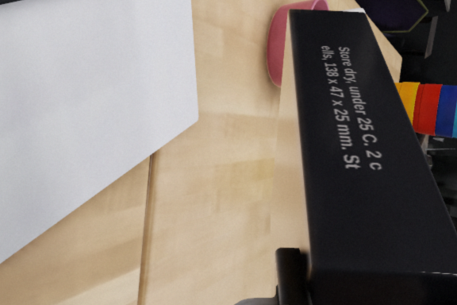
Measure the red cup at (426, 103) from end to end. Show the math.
Physical size ≈ 8.4 cm
Edge pixels: (422, 134), (429, 84)
Apparent size = √((429 - 422)² + (134 - 84)²) = 50 px
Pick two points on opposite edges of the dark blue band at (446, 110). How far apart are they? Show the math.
Physical size ≈ 8.4 cm
Edge pixels: (442, 136), (450, 85)
Apparent size = √((450 - 442)² + (136 - 85)²) = 52 px
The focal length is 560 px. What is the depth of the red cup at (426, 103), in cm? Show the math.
Distance from the camera = focal length × physical size / apparent size = 560 × 8.4 / 50 = 94.1 cm
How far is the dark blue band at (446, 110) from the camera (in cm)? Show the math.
Distance from the camera = focal length × physical size / apparent size = 560 × 8.4 / 52 = 90.5 cm
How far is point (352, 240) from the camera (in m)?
0.136
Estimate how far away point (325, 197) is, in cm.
14.9
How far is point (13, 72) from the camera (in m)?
0.293
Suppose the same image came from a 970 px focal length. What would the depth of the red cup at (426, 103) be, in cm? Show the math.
Distance from the camera = focal length × physical size / apparent size = 970 × 8.4 / 50 = 163.0 cm
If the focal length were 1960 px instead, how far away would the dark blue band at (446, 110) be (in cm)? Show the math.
Distance from the camera = focal length × physical size / apparent size = 1960 × 8.4 / 52 = 316.6 cm
